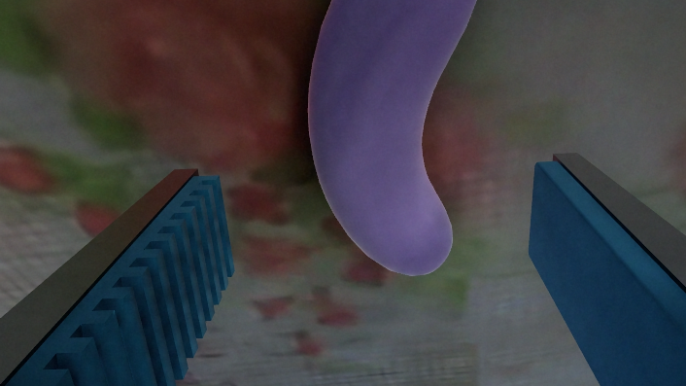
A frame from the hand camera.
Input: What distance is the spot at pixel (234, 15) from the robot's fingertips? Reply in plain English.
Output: The distance separating the spot at pixel (234, 15) from the fingertips is 4.0 centimeters.
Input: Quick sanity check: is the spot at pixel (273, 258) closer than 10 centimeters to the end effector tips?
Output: yes
